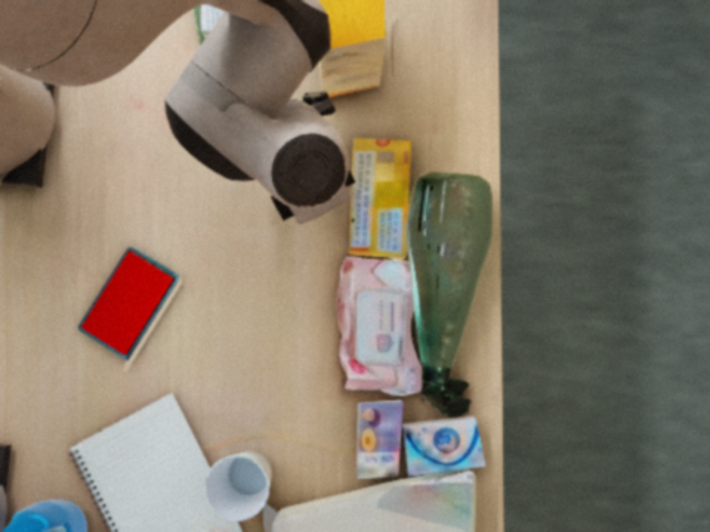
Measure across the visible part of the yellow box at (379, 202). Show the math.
True size: about 14.9 cm
Edge pixels: (377, 256), (382, 139)
Apparent size = sqrt((382 - 377)^2 + (256 - 139)^2) = 117 px
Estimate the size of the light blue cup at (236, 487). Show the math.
True size: about 7.7 cm
Edge pixels: (205, 495), (270, 479)
Apparent size = sqrt((270 - 205)^2 + (495 - 479)^2) = 67 px
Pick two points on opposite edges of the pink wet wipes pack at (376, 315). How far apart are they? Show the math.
True size: about 16.6 cm
Edge pixels: (372, 258), (383, 391)
Apparent size = sqrt((383 - 372)^2 + (391 - 258)^2) = 133 px
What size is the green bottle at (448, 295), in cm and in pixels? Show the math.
True size: about 23.6 cm
Edge pixels: (448, 173), (448, 367)
Apparent size = 367 - 173 = 194 px
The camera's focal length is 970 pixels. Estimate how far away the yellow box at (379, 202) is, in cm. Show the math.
Depth = focal length * true size / apparent size = 970 * 14.9 / 117 = 123.5 cm
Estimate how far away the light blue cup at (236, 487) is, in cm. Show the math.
Depth = focal length * true size / apparent size = 970 * 7.7 / 67 = 111.5 cm
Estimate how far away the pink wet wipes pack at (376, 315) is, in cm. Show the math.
Depth = focal length * true size / apparent size = 970 * 16.6 / 133 = 121.1 cm
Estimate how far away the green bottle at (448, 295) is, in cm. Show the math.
Depth = focal length * true size / apparent size = 970 * 23.6 / 194 = 118.0 cm
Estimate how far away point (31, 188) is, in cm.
125.2
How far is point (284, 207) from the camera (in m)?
1.055
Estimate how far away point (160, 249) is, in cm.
124.1
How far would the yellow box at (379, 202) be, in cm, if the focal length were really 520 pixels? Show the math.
Depth = focal length * true size / apparent size = 520 * 14.9 / 117 = 66.2 cm
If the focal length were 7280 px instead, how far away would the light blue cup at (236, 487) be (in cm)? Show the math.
Depth = focal length * true size / apparent size = 7280 * 7.7 / 67 = 836.7 cm
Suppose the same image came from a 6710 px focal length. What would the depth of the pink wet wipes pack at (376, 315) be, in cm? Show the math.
Depth = focal length * true size / apparent size = 6710 * 16.6 / 133 = 837.5 cm
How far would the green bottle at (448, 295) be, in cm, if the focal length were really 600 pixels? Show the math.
Depth = focal length * true size / apparent size = 600 * 23.6 / 194 = 73.0 cm
